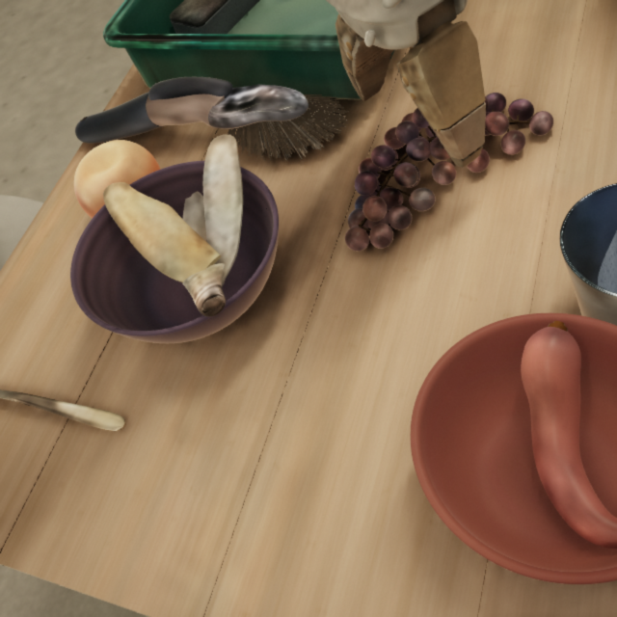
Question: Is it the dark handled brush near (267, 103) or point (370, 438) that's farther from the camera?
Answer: dark handled brush near (267, 103)

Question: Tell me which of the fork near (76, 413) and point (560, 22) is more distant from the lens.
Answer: point (560, 22)

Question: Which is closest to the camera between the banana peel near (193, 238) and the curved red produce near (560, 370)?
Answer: curved red produce

